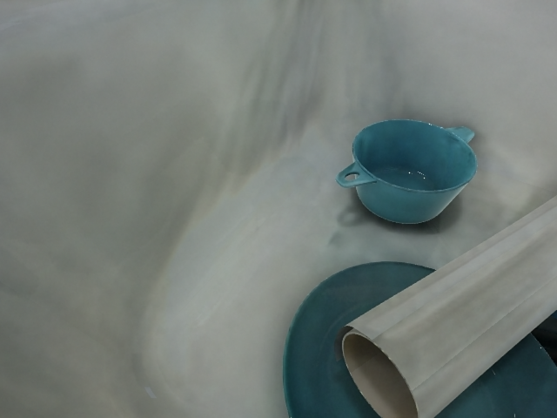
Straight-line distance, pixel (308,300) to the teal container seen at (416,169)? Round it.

It comes to 7 inches.

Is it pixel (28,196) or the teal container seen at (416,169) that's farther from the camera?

The farther one is the teal container seen at (416,169).

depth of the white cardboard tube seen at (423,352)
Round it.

Somewhere near 5 inches.

